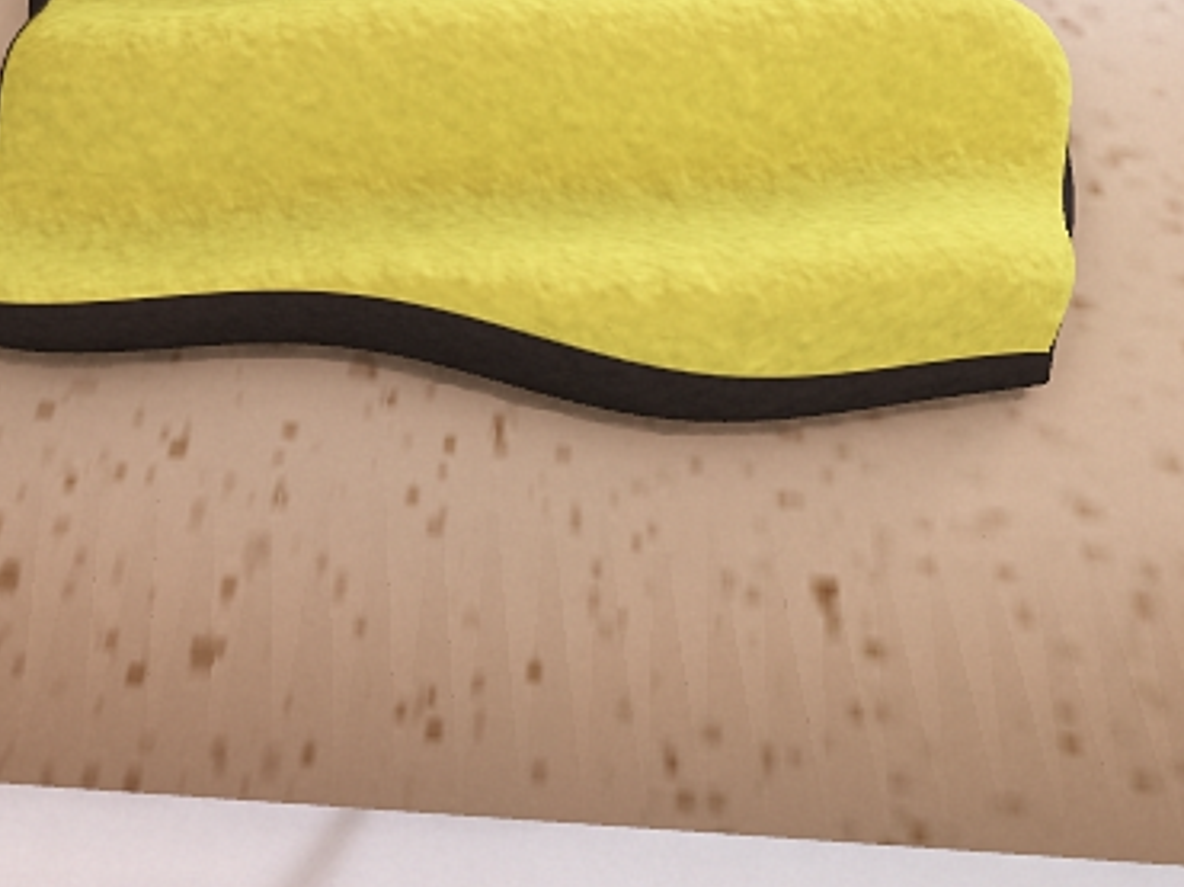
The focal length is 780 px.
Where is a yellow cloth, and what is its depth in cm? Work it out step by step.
Pixel: (753, 97)
Opposite edges: (6, 55), (1071, 168)
Size in pixels = √((1071 - 6)² + (168 - 55)²) = 1071 px
Real size ≈ 24.3 cm
Depth = focal length · real size / size in pixels = 780 · 24.3 / 1071 = 17.7 cm
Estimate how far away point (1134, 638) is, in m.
0.166
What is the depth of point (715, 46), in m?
0.171
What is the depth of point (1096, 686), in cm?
16.3
